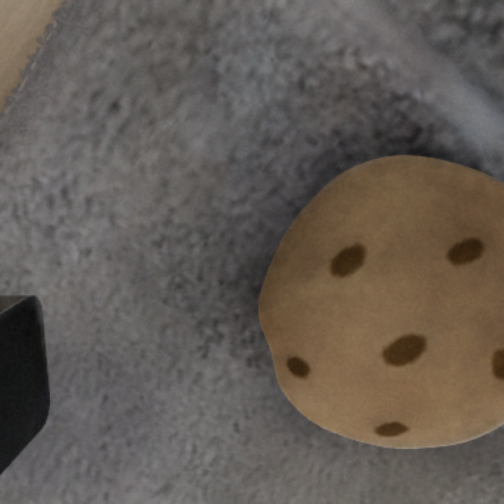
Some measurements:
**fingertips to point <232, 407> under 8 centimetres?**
yes

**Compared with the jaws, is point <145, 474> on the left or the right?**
left

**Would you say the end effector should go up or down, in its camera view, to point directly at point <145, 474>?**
down

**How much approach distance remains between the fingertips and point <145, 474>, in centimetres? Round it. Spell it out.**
two centimetres

